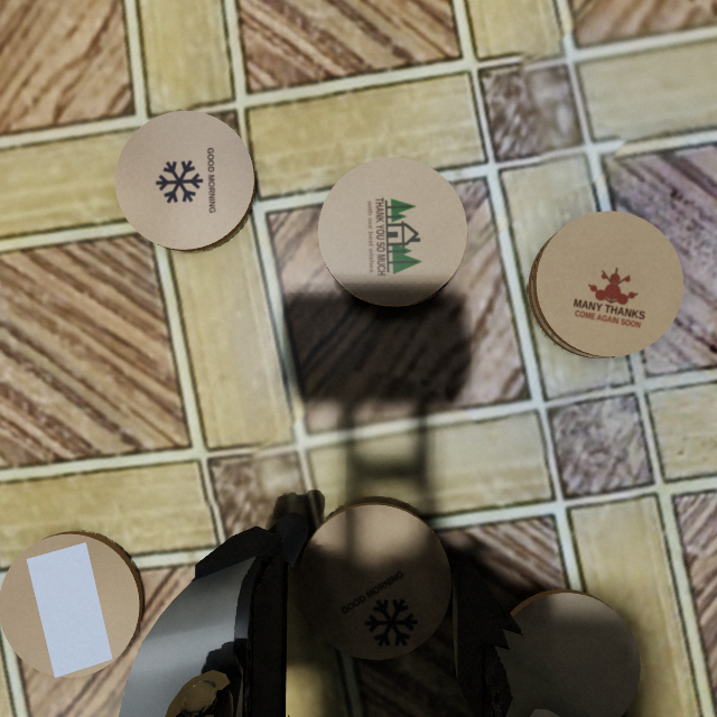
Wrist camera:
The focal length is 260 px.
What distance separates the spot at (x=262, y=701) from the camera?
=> 61 millimeters
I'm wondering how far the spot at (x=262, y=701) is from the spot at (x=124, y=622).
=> 78 millimeters
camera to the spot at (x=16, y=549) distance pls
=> 102 millimeters
